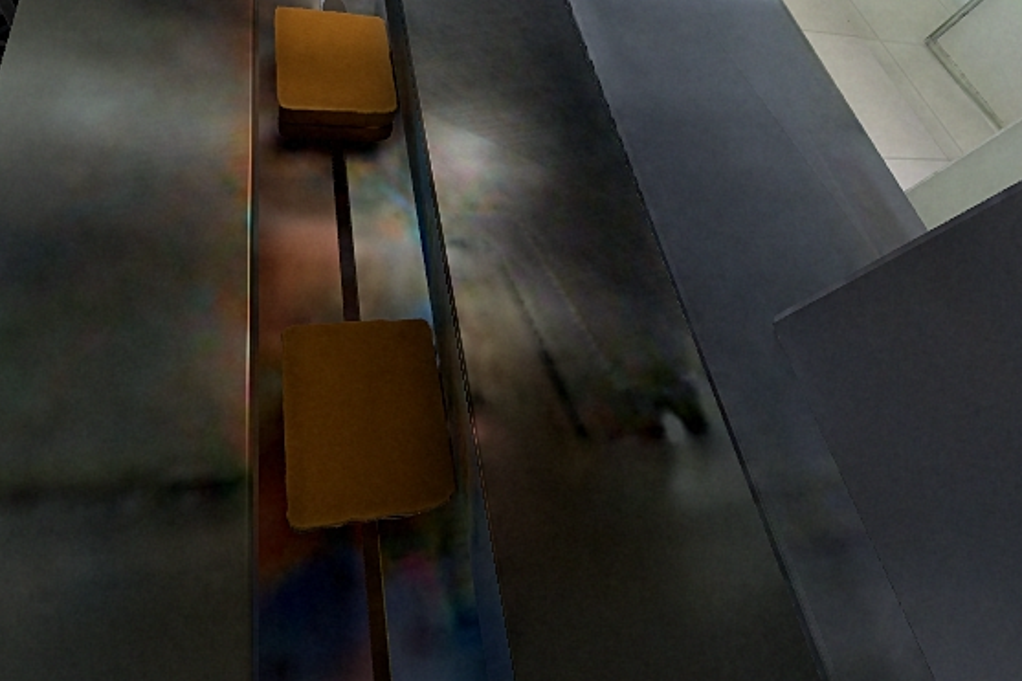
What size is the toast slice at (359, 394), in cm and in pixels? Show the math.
Actual size ≈ 8.4 cm
Opposite edges: (352, 321), (372, 519)
Size in pixels = sqrt((372 - 352)^2 + (519 - 321)^2) = 199 px
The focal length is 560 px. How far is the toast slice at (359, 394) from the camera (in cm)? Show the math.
Depth = focal length * actual size / size in pixels = 560 * 8.4 / 199 = 23.6 cm
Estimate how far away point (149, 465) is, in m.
0.201
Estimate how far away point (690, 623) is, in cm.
22.0
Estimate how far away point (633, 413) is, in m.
0.258
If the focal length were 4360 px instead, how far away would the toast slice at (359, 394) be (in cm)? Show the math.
Depth = focal length * actual size / size in pixels = 4360 * 8.4 / 199 = 184.0 cm
